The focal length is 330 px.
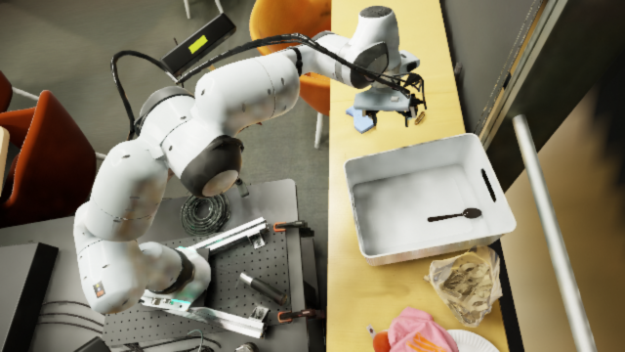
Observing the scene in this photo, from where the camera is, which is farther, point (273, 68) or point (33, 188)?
point (33, 188)

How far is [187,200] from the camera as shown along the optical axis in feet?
3.85

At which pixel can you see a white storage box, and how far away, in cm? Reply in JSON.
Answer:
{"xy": [385, 227], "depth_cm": 99.8}

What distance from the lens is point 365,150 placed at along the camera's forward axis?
114.1 cm

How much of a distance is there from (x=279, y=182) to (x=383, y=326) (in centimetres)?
54.8

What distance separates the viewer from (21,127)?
1791mm

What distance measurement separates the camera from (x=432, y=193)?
3.340 feet

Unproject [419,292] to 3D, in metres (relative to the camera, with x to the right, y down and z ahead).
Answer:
(0.295, 0.322, 0.911)

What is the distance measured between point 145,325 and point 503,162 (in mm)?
1272

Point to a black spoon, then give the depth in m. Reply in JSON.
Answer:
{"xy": [472, 211], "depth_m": 0.957}

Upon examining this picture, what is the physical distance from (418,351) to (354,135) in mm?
691

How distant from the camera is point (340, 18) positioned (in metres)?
1.46

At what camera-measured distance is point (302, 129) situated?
212.9cm

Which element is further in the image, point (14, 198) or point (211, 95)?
point (14, 198)

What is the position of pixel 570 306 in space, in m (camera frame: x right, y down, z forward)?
(0.540, 0.273, 0.691)

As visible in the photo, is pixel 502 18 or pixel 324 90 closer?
pixel 502 18

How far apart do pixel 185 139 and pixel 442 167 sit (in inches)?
32.01

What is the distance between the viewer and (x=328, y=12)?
5.737 feet

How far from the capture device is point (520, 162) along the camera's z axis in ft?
3.71
